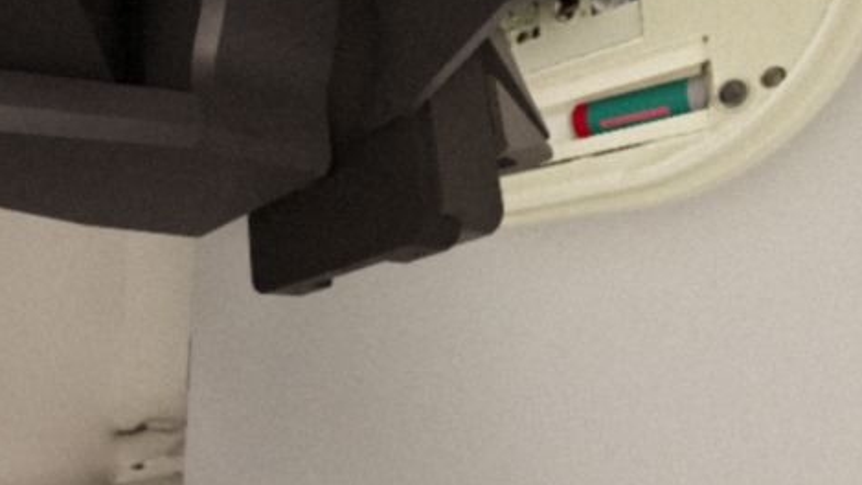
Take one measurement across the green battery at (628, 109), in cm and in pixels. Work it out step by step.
Physical size ≈ 4.7 cm
Edge pixels: (571, 124), (707, 90)
Size in pixels = √((707 − 571)² + (124 − 90)²) = 140 px
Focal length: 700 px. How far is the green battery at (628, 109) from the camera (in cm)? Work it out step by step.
Depth = focal length × physical size / size in pixels = 700 × 4.7 / 140 = 23.5 cm
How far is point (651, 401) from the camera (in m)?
0.261
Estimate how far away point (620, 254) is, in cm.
27.5
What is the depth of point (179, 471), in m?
0.663
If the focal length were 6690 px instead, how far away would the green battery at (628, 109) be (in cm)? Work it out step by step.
Depth = focal length × physical size / size in pixels = 6690 × 4.7 / 140 = 224.6 cm
